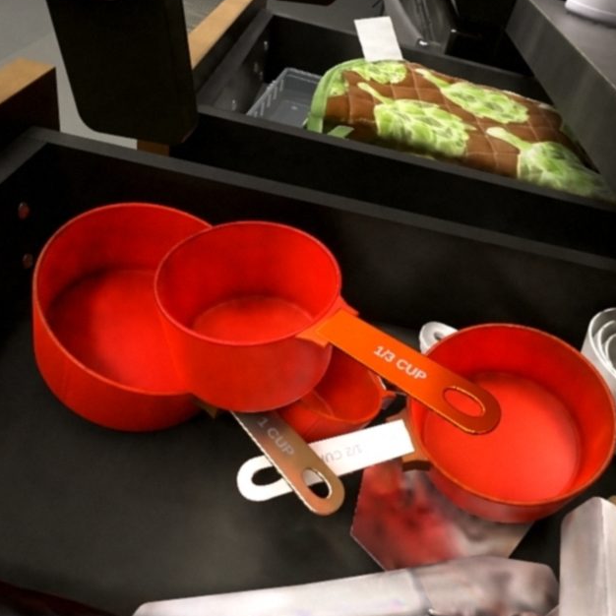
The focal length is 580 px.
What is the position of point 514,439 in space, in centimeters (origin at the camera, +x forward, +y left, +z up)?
(24.6, -8.8, -5.6)

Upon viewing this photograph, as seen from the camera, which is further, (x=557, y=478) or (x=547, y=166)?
(x=547, y=166)

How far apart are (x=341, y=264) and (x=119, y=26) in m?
0.223

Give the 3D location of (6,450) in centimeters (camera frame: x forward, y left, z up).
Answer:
(23.0, 11.6, -5.5)

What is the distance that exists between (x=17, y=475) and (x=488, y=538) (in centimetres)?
18.5

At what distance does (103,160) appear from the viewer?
288 mm

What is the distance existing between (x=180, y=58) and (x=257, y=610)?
163mm

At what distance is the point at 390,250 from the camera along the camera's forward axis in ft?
0.994

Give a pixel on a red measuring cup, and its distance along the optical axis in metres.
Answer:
(242, 329), 0.235 metres

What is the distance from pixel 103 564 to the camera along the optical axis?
0.204 m

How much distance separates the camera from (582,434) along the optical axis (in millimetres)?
241

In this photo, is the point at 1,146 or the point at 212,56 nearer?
the point at 1,146

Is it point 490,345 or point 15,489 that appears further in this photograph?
point 490,345

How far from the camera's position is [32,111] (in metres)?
0.292

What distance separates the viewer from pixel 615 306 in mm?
310

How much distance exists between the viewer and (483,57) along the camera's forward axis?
0.643m

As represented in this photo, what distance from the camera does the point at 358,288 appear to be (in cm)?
32.0

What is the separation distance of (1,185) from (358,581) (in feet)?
0.700
